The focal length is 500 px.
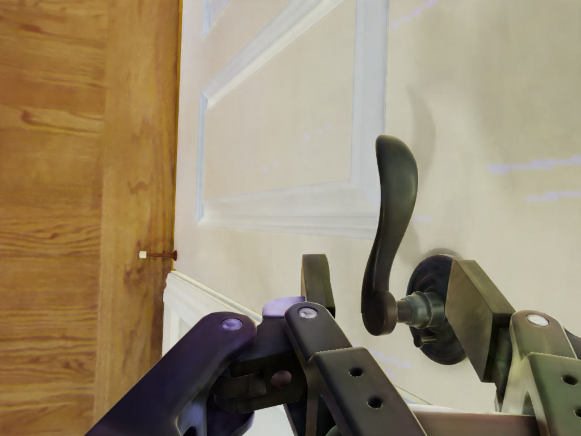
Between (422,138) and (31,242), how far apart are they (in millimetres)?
936

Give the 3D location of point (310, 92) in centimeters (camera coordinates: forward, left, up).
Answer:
(49.0, -1.9, 12.4)

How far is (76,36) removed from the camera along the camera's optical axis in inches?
41.52

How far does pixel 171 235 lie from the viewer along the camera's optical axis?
1.14 m

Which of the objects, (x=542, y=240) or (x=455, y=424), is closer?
(x=455, y=424)

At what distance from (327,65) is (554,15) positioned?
240mm

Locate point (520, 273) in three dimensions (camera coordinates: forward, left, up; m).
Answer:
(0.253, -0.117, -0.028)

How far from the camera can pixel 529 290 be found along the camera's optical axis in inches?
9.76

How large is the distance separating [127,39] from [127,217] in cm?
39.2

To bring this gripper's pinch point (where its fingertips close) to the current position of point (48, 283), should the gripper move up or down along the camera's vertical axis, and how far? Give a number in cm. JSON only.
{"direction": "down", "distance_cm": 11.4}

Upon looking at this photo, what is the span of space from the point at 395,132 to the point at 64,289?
908mm

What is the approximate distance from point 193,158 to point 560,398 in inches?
36.22

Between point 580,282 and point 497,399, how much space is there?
0.409ft

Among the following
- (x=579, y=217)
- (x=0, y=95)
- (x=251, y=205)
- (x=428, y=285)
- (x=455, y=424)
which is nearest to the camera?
(x=455, y=424)

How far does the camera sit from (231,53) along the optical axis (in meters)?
0.75

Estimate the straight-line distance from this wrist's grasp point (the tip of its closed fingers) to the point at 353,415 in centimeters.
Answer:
9.0

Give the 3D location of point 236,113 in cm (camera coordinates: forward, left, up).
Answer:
(71.5, 7.8, 15.0)

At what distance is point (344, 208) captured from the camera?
1.441ft

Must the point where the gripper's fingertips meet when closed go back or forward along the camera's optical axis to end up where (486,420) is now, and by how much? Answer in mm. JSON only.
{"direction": "back", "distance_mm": 78}

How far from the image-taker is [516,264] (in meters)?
0.26

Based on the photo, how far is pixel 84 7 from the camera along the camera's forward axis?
1.06m

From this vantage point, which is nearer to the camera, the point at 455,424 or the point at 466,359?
the point at 455,424

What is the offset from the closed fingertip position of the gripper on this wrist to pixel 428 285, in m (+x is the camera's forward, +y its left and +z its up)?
(0.137, -0.053, -0.020)

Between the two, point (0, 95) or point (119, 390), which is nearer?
point (0, 95)

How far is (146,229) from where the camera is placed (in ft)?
3.65

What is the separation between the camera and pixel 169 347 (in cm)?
104.7

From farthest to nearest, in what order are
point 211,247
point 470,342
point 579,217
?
point 211,247
point 579,217
point 470,342
